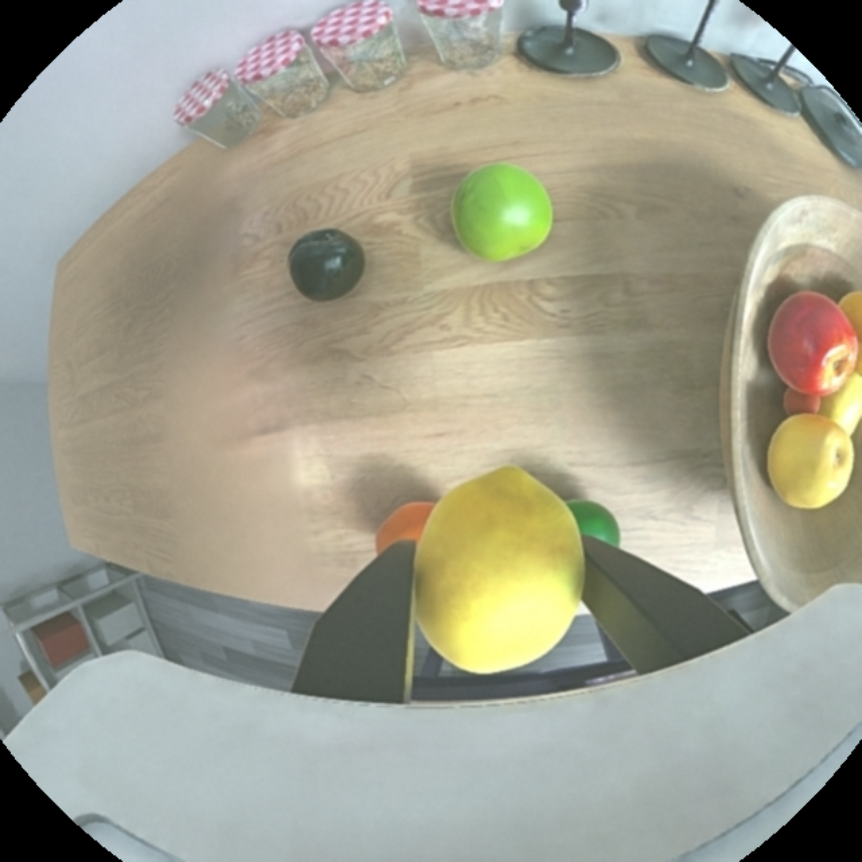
- the glass jar at [473, 42] L/R of the gripper: right
- remaining fingertip advance to the glass jar at [473, 42] (mm): 95
- nearest to gripper (the yellow fruit at [812, 446] | the bright green fruit at [511, 214]): bright green fruit
